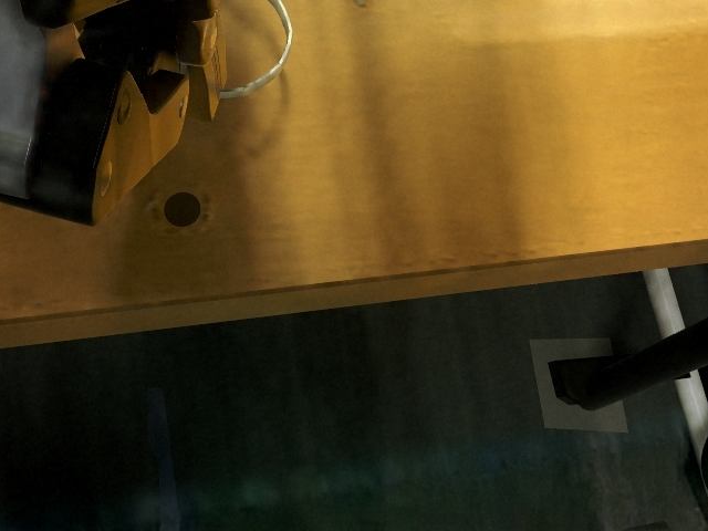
closest to cam between pixel [55, 523] and the rubber band at [278, 4]? It's the rubber band at [278, 4].
Let me know the depth of pixel [99, 529]. It's roughly 103.3 cm from the lens.
More than 180 cm between the camera and pixel [407, 356]? No.
Please report the distance between the lens and pixel [207, 530]. Maybe 105.2 cm.
Which of pixel [668, 440] and pixel [443, 38] is at the greater distance from the camera? That's pixel [668, 440].
